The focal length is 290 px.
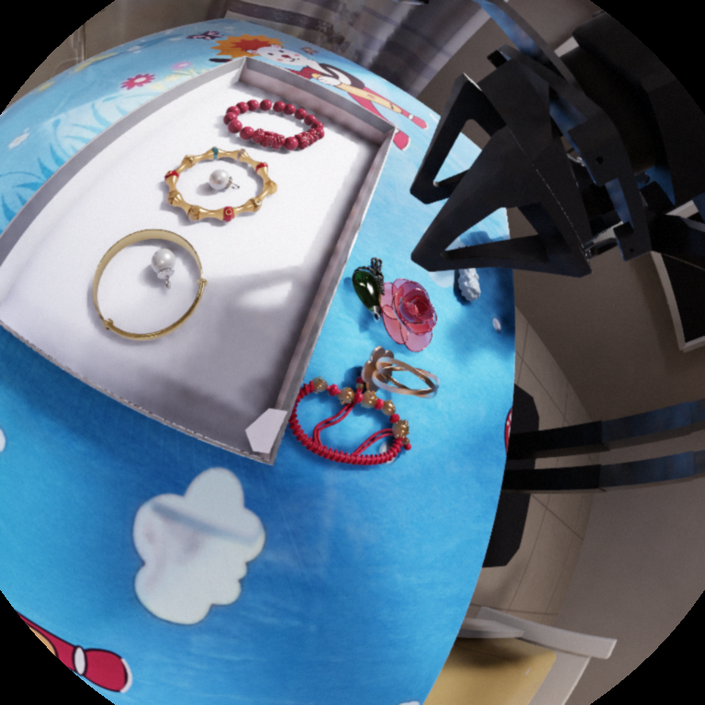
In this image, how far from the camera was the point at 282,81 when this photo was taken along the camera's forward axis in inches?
7.60

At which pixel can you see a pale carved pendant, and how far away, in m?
(470,285), 0.228 m

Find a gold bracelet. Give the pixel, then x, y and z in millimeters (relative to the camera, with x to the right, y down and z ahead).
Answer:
[267, 186], at (-55, -107, 164)

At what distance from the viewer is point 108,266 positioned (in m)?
0.113

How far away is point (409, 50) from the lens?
45.5 cm

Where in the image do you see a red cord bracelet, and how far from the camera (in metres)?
[366, 398], 0.158 metres

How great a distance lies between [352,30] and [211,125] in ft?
2.021

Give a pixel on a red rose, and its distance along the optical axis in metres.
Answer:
[402, 303], 0.181 metres

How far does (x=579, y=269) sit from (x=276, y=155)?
8.37 inches

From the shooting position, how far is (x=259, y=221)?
16.2 centimetres

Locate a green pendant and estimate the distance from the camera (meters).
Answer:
(372,296), 0.176 meters

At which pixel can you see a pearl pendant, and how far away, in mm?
(165, 260), 119 mm

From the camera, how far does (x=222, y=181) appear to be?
147mm

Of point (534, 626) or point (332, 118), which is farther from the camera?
point (534, 626)

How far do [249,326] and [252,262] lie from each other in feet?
0.129

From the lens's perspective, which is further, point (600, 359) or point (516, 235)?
point (600, 359)

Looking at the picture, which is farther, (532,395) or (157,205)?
(532,395)

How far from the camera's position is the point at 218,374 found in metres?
0.130

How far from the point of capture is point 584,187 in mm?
79

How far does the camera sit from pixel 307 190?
18.7 centimetres

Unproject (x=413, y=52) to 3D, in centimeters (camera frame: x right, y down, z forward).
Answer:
(15.7, -76.9, 45.6)

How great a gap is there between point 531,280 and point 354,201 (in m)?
1.482

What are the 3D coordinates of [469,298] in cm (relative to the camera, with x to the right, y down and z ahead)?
(9.9, -4.6, 23.2)
